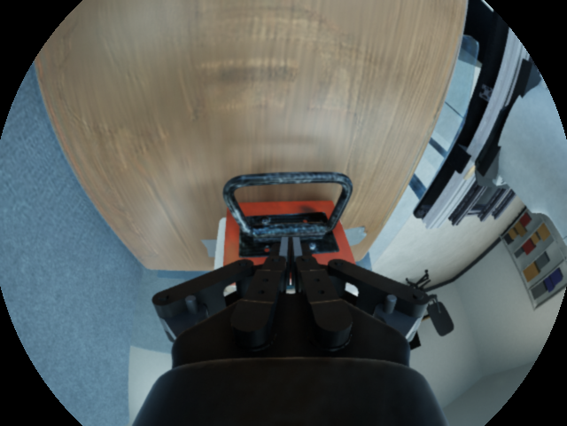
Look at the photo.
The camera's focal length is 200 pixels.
- The spot at x=336, y=153: left or right of the hand?
- right
- Side of the spot at x=460, y=216 with respect to the end effector: left or right?
- right
- Need the left-right offset of the spot at x=359, y=254 wrt the fingertips.
- right by 0.119 meters
